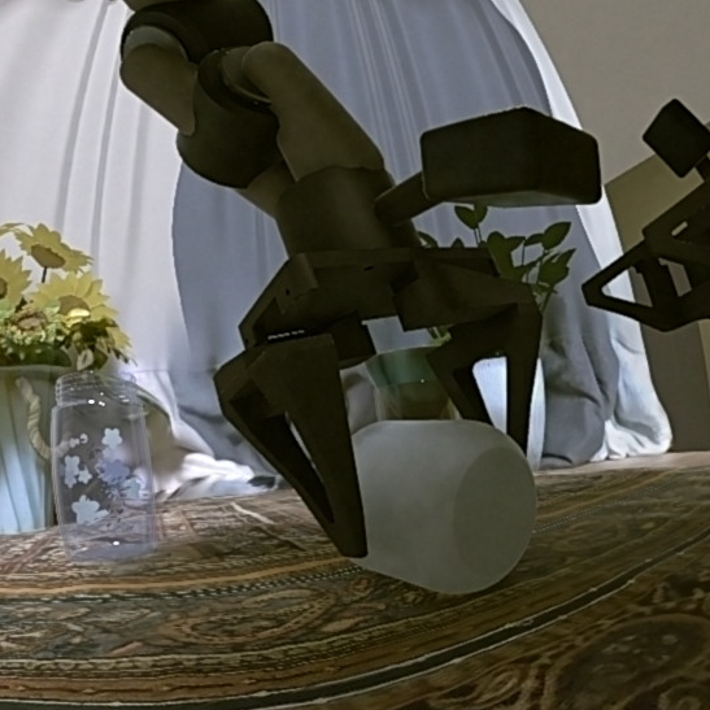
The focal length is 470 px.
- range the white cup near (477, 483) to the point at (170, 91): 204 millimetres.
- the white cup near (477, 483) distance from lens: 153 millimetres.
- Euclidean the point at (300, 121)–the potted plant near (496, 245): 445 millimetres.
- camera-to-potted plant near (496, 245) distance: 573 millimetres.
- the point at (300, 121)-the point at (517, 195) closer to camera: The point at (517, 195).
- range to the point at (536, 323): 203 millimetres.
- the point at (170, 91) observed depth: 178 millimetres.
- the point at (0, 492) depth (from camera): 376 millimetres.
